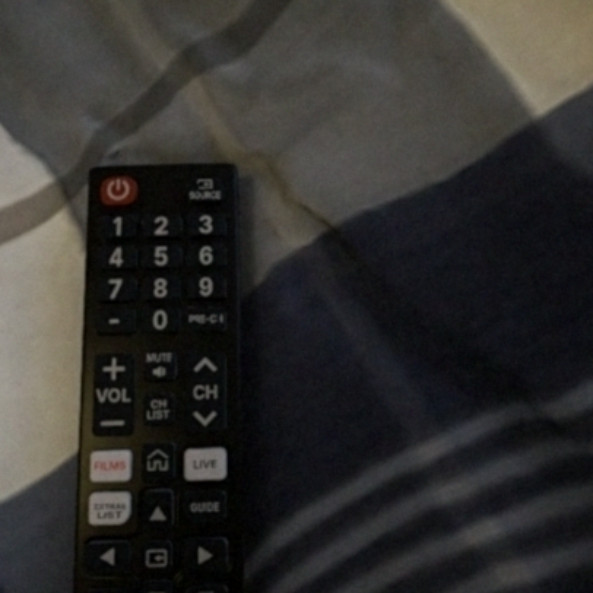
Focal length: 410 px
Which is nearer in depth, the spot at x=272, y=225 or the spot at x=107, y=314?
The spot at x=107, y=314.
Which one's further back, the spot at x=218, y=557 or the spot at x=31, y=478?
The spot at x=31, y=478.
Quick one: depth of the spot at x=81, y=81?
Approx. 5.3 inches.
From the camera, how far is the spot at x=228, y=200?
Approx. 4.5 inches.
What's the distance from my viewpoint to the spot at x=123, y=235?
Approx. 4.2 inches.
